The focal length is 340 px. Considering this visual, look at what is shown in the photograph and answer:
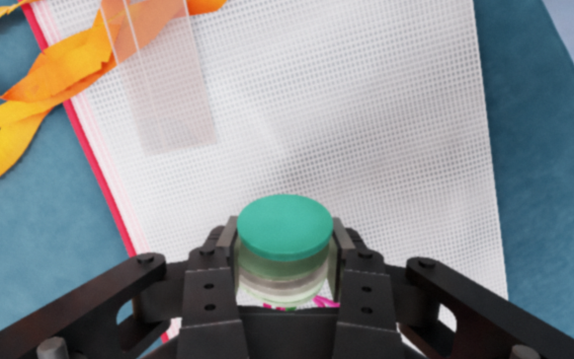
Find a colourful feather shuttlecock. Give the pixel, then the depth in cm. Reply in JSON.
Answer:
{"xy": [290, 265], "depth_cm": 12.7}

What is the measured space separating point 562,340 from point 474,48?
18.0 cm

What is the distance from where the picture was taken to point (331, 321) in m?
0.079

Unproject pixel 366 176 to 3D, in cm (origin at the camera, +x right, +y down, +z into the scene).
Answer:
(5.1, -0.1, 21.8)

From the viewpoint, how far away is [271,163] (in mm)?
210

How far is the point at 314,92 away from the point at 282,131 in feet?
0.097

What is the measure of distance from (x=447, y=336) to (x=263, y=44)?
172mm

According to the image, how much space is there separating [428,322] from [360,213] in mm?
120

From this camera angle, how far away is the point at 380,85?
0.209 m

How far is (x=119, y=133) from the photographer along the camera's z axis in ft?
0.682

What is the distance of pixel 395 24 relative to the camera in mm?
203

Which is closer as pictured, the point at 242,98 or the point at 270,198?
the point at 270,198

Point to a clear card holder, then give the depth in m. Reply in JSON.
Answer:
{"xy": [134, 34], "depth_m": 0.190}

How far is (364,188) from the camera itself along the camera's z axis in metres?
0.219

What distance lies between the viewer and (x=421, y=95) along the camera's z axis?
0.211m

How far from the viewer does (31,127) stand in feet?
0.686

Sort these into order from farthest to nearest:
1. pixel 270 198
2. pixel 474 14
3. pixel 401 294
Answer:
pixel 474 14 > pixel 270 198 > pixel 401 294

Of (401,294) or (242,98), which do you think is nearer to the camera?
(401,294)

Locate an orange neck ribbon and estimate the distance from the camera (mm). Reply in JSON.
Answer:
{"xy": [87, 57], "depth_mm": 193}

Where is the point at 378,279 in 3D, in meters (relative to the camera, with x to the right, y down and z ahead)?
(0.024, 0.026, 0.087)
